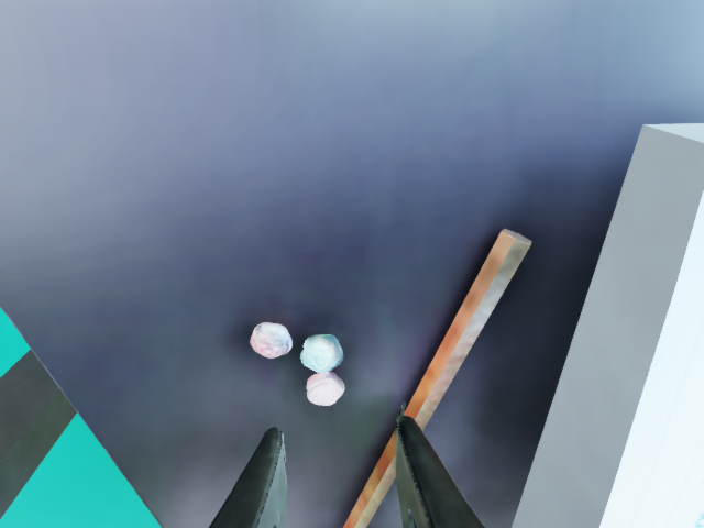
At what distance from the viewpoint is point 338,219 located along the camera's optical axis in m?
0.083

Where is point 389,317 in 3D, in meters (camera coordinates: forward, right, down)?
(0.096, 0.010, 0.014)

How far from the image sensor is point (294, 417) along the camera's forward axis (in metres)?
0.111

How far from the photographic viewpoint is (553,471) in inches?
3.23

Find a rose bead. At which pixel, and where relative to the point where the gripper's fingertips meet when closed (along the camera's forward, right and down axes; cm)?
[330,388], offset (0.0, -0.3, -1.2)

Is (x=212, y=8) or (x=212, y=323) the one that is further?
(x=212, y=323)

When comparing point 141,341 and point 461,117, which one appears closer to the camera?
point 461,117

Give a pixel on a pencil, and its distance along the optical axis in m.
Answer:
[451,350], 0.094 m

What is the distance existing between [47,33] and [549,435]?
0.124 m

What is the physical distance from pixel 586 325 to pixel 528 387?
1.99 inches

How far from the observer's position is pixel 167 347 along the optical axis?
96 mm

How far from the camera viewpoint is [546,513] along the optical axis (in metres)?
0.086

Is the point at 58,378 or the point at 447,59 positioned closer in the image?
the point at 447,59

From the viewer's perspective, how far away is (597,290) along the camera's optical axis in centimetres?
6.5

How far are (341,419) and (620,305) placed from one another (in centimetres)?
8.1

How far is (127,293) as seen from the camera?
0.088 meters

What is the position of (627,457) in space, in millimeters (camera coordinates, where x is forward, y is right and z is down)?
(63, 46, 32)

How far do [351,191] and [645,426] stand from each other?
6.6 cm

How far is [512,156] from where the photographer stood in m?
0.079
